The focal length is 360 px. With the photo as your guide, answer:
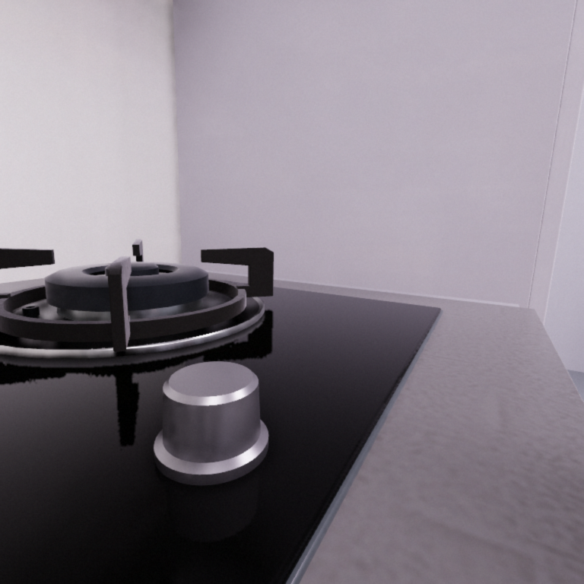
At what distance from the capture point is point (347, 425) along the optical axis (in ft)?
0.495

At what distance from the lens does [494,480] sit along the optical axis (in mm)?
130

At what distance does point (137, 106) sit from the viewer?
612 millimetres

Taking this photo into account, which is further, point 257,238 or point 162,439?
point 257,238

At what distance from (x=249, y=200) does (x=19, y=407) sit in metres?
0.504

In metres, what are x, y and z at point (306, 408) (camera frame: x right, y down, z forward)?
(0.006, 0.053, 0.163)

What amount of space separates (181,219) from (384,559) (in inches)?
26.54

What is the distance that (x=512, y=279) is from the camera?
456 mm

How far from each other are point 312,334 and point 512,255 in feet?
1.076

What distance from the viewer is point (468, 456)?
0.143 meters

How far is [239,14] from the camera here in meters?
0.569

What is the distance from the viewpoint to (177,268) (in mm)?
336

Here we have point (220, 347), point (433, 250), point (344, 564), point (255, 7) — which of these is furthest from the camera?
point (255, 7)

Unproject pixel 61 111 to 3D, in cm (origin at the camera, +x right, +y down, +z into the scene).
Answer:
(-32.5, -25.4, 50.8)

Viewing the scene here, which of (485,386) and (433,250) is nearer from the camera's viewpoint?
(485,386)

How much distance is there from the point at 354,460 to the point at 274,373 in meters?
0.077

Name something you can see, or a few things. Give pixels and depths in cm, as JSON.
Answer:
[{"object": "hob knob", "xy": [226, 436], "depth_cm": 11.7}]

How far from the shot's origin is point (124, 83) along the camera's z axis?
1.926ft
